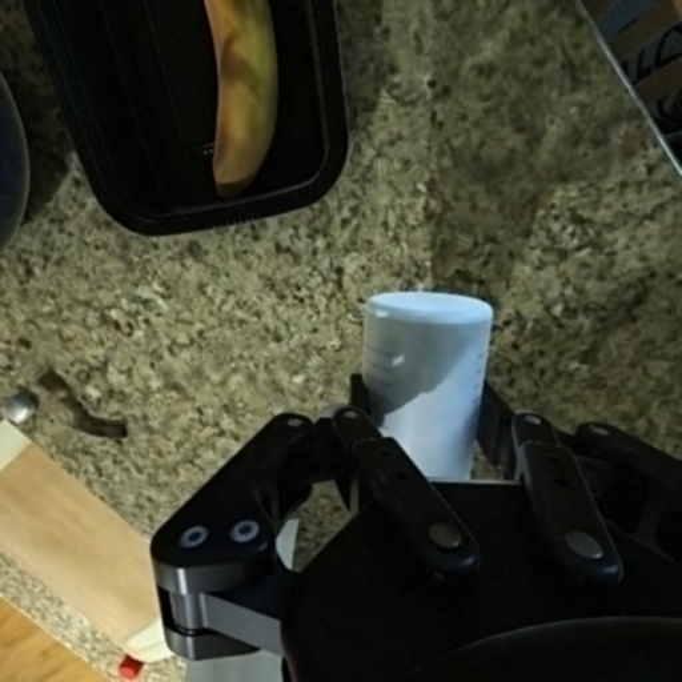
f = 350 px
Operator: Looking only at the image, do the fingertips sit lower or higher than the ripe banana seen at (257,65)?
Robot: lower
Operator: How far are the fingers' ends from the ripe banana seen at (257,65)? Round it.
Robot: around 18 cm
